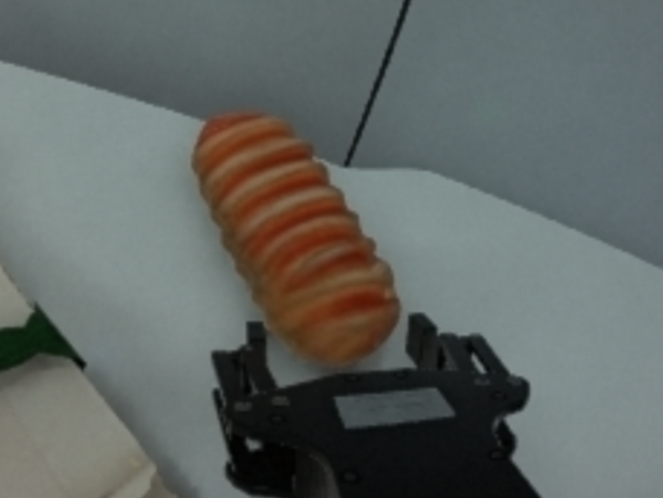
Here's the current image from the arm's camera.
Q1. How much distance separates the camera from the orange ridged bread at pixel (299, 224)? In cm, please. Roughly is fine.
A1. 23 cm

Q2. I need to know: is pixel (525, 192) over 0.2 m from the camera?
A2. yes

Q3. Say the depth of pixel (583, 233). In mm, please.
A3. 349 mm

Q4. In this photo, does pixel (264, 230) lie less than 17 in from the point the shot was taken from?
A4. yes

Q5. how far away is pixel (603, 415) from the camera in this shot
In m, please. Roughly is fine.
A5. 0.26 m

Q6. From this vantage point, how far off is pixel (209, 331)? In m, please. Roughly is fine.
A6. 0.23 m

